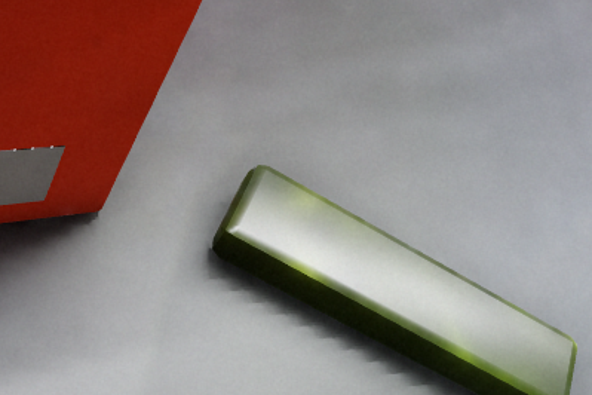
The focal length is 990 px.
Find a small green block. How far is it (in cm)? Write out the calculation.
Position in the image: (328, 247)
Endpoints: (230, 204), (571, 386)
Span in the image = √((571 − 230)² + (386 − 204)²) = 387 px
True span ≈ 8.4 cm
Distance = focal length × true span / span in the image = 990 × 8.4 / 387 = 21.5 cm
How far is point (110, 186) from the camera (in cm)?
18.8
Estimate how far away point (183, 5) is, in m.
0.148
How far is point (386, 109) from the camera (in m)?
0.251
